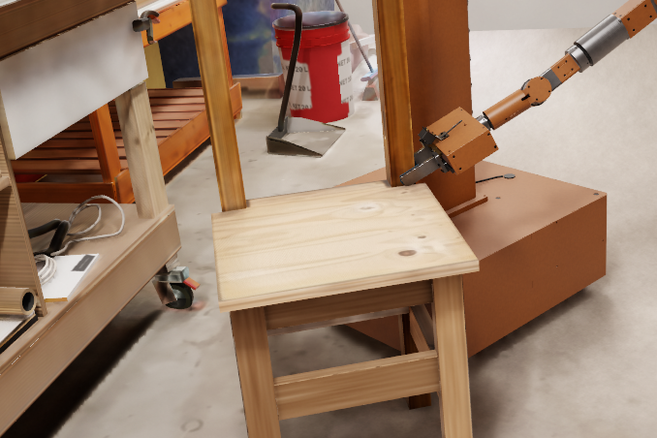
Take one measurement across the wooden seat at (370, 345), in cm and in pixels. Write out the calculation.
Physical size ≈ 35.7 cm
Endpoints: (236, 357), (466, 338)
Size in pixels = √((466 − 236)² + (357 − 338)²) = 231 px
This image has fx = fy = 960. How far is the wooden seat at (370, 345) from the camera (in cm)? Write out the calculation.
Distance = focal length × physical size / size in pixels = 960 × 35.7 / 231 = 148.4 cm
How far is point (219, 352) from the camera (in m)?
2.171
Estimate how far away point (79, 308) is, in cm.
191.7
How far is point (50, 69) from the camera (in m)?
1.809
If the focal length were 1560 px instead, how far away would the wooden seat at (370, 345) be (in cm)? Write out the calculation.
Distance = focal length × physical size / size in pixels = 1560 × 35.7 / 231 = 241.1 cm
